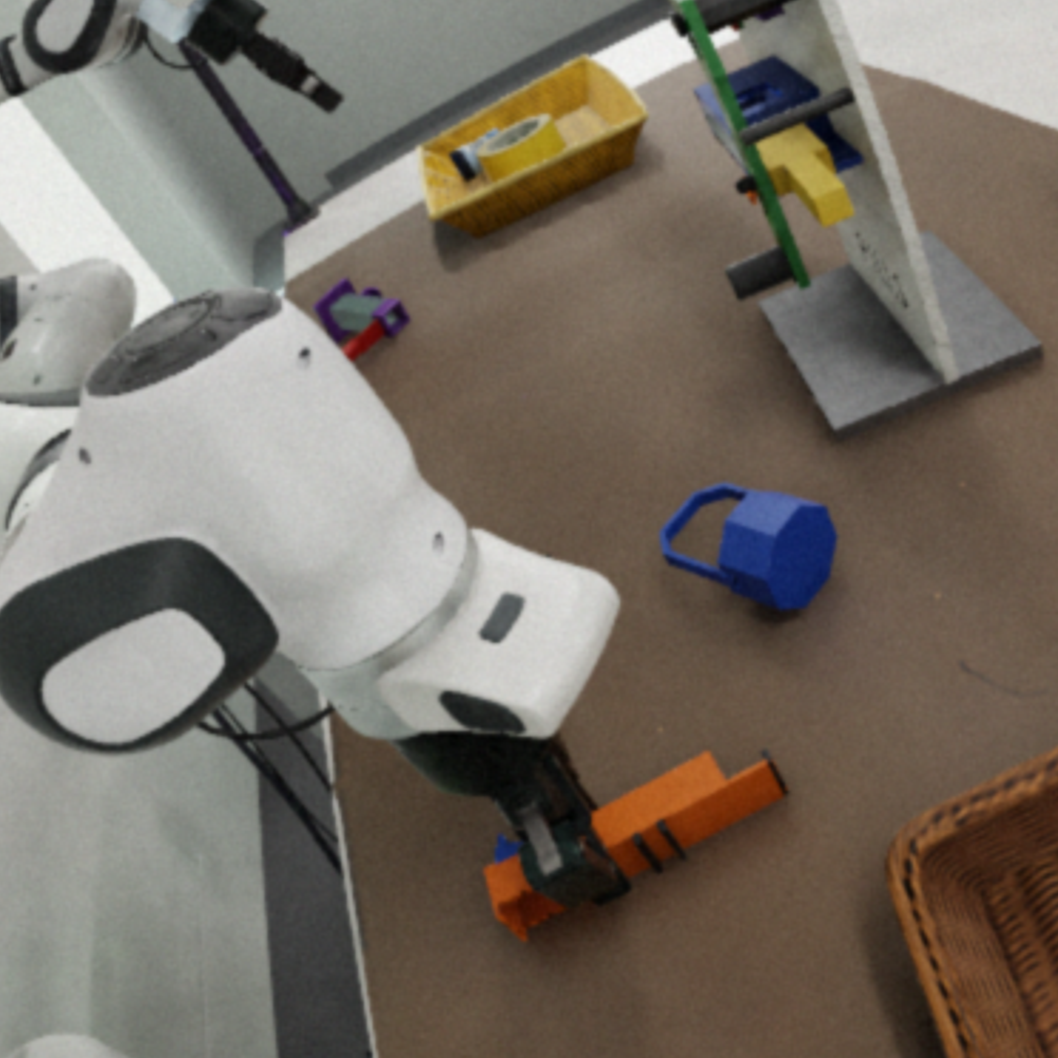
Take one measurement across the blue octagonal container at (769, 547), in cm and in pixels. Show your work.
Real size ≈ 6.1 cm
Edge pixels: (733, 592), (762, 492)
Size in the image = √((762 - 733)² + (592 - 492)²) = 104 px
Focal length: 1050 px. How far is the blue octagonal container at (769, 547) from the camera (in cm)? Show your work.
Depth = focal length × real size / size in the image = 1050 × 6.1 / 104 = 61.6 cm
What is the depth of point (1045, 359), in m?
0.64
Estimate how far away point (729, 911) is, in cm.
50.5
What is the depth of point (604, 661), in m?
0.66
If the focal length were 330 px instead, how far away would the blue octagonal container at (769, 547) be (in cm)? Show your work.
Depth = focal length × real size / size in the image = 330 × 6.1 / 104 = 19.4 cm
